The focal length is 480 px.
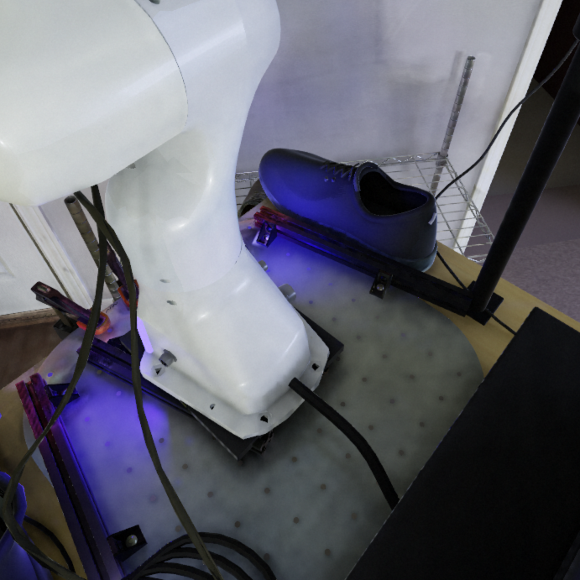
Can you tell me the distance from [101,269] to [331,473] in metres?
0.33

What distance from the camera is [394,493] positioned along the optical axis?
456 mm

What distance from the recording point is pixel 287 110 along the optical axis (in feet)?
4.04

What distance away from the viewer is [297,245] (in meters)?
0.70

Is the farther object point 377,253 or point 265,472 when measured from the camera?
point 377,253

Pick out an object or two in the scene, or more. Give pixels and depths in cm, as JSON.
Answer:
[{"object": "shoe rack", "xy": [471, 60], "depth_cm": 110.8}]

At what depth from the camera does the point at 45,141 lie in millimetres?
256

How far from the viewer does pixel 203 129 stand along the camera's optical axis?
0.35 m

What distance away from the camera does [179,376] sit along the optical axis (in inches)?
21.38

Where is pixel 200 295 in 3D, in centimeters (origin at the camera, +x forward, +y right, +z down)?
(45.5, -8.3, 0.3)

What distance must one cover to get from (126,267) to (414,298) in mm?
437

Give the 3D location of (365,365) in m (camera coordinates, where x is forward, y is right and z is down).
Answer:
(0.584, 0.093, 0.090)

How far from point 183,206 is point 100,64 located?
136 millimetres

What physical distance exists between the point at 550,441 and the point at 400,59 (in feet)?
3.41

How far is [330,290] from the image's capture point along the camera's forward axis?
25.68 inches

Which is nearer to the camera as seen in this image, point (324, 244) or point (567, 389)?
point (567, 389)

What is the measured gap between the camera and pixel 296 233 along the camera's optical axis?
0.68 m
